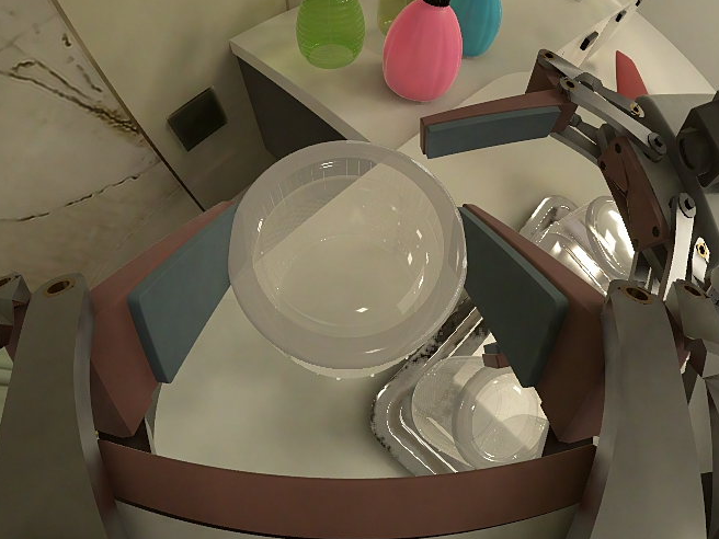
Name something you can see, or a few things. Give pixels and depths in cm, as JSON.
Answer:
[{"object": "black wall socket", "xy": [205, 107], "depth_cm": 46.2}, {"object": "green spray bottle", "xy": [333, 46], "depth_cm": 32.9}, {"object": "pink spray bottle", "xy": [418, 50], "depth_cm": 29.0}]

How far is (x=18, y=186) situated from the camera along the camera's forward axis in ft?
0.89

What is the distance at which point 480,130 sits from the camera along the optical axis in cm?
11.6

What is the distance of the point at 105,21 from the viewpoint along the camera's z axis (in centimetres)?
22.8

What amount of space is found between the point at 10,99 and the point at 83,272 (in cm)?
39.0

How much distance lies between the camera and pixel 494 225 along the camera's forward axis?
80mm

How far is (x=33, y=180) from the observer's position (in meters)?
0.29

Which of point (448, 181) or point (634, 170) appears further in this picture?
point (448, 181)

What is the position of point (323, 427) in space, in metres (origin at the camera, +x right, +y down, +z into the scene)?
(-0.028, 0.128, 0.245)

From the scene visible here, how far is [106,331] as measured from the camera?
39mm

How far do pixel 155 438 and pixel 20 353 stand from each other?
0.957 ft

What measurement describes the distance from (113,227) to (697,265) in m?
0.72

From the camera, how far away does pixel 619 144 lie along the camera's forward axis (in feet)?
0.33

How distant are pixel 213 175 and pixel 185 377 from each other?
495 millimetres

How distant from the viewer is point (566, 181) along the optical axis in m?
0.33

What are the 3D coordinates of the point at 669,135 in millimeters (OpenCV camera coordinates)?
(133, -56, 89)

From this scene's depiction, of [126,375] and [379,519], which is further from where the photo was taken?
[126,375]

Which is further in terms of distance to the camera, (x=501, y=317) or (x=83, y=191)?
(x=83, y=191)
